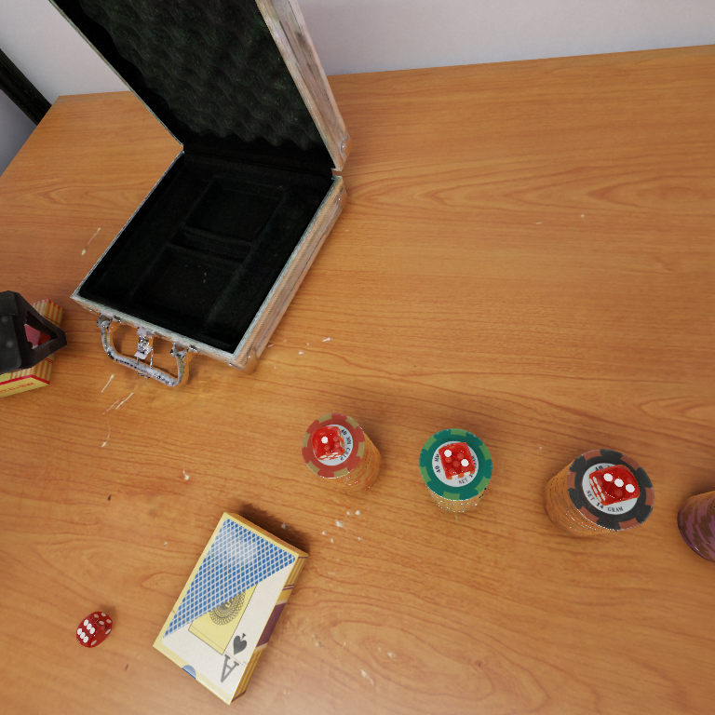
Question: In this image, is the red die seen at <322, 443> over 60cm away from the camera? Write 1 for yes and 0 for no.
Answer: 0

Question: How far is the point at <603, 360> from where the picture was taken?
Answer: roughly 30.6cm

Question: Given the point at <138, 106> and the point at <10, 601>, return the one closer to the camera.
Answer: the point at <10, 601>

